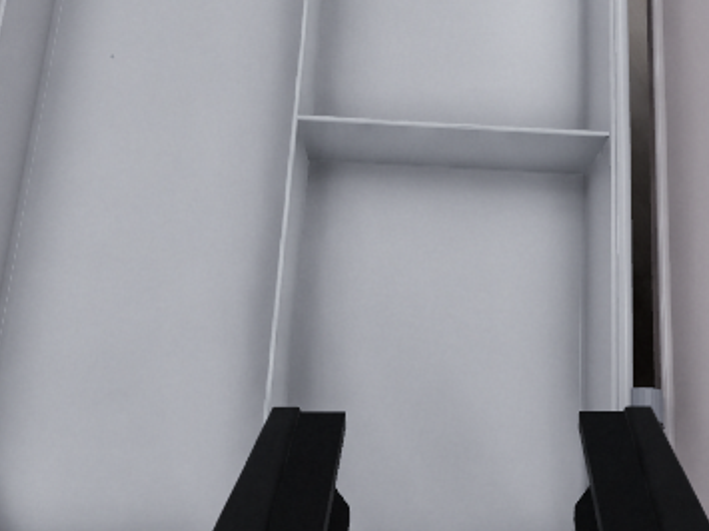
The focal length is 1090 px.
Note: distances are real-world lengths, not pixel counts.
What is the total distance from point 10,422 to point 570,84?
16.4cm

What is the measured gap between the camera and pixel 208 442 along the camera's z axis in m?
0.26

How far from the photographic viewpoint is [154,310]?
27.4 centimetres

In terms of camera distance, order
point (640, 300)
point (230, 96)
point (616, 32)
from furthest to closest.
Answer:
point (640, 300), point (230, 96), point (616, 32)

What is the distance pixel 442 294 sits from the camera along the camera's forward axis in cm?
27.1

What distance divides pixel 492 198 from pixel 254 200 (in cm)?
6.1

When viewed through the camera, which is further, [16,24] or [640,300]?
[640,300]

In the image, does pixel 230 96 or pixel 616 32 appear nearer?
pixel 616 32

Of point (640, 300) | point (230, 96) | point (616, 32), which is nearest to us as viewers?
point (616, 32)

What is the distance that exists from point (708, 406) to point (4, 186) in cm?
18.0

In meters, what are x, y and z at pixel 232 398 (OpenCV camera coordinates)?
(-0.029, 0.032, 0.266)

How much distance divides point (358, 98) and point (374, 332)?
0.06m

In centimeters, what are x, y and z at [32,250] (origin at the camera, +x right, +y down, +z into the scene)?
(-8.0, -0.4, 28.1)

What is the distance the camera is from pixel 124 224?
0.924ft

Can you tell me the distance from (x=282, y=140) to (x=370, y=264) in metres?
0.04

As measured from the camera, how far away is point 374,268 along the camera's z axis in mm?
274

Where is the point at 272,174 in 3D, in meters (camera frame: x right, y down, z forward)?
(-0.021, -0.023, 0.284)

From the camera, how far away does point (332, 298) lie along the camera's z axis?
27.3cm

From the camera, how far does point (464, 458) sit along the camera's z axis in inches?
10.17

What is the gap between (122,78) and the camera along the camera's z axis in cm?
29.5

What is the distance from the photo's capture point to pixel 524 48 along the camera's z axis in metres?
0.29

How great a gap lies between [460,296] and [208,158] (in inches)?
2.94
